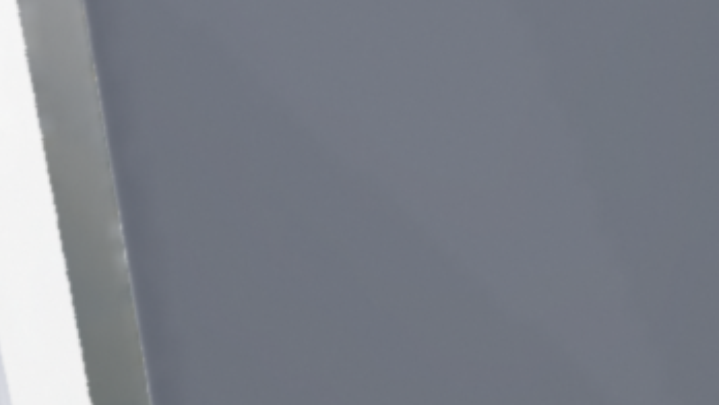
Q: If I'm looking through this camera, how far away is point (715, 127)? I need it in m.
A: 0.813
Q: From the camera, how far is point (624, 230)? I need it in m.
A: 0.830
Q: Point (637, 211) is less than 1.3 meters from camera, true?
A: Yes.
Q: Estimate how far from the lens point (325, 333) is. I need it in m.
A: 0.834
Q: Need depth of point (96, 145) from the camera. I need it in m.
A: 0.780
